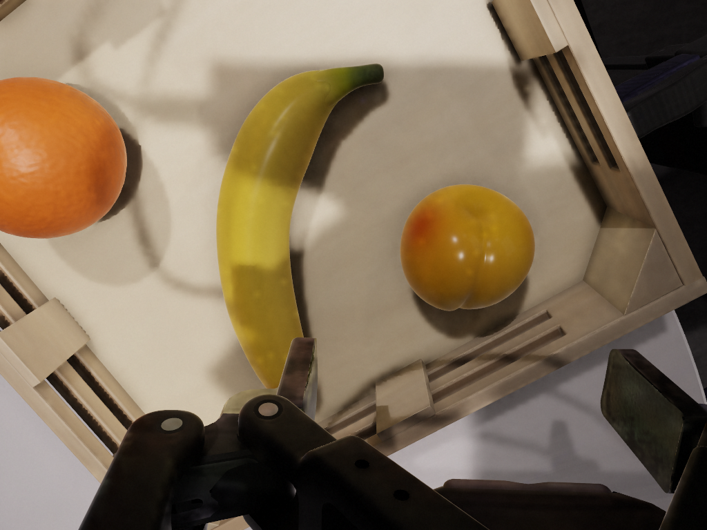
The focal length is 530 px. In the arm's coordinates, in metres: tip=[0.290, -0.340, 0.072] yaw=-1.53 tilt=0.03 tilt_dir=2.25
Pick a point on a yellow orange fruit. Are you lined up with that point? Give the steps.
Yellow orange fruit: pixel (465, 241)
Spot straight below the gripper: (430, 284)
Gap right in the image ~ 0.012 m
Gap up in the image ~ 0.022 m
Image right, in the arm's axes = (cos(yaw), sin(yaw)) = (cos(-1.53), sin(-1.53)) = (0.041, -0.999)
Image up, in the arm's axes = (-sin(yaw), cos(yaw)) = (0.999, 0.041)
Move = gap right * image right + gap up * image up = 0.012 * (0.041, -0.999) + 0.022 * (0.999, 0.041) = (0.022, -0.011) m
New position = tip + move = (0.290, -0.340) + (0.022, -0.011) = (0.312, -0.351) m
Length of the move = sqrt(0.022**2 + (-0.011)**2) = 0.025 m
Lined up (within 0.02 m)? 0.025 >= 0.02, so no
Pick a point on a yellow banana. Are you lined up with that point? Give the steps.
Yellow banana: pixel (277, 134)
Spot straight below the gripper: (430, 284)
Gap right in the image ~ -0.070 m
Gap up in the image ~ 0.060 m
Image right, in the arm's axes = (cos(yaw), sin(yaw)) = (cos(-1.53), sin(-1.53)) = (0.041, -0.999)
Image up, in the arm's axes = (-sin(yaw), cos(yaw)) = (0.999, 0.041)
Move = gap right * image right + gap up * image up = -0.070 * (0.041, -0.999) + 0.060 * (0.999, 0.041) = (0.057, 0.072) m
New position = tip + move = (0.290, -0.340) + (0.057, 0.072) = (0.347, -0.268) m
Length of the move = sqrt(0.057**2 + 0.072**2) = 0.092 m
Lined up (within 0.02 m)? 0.092 >= 0.02, so no
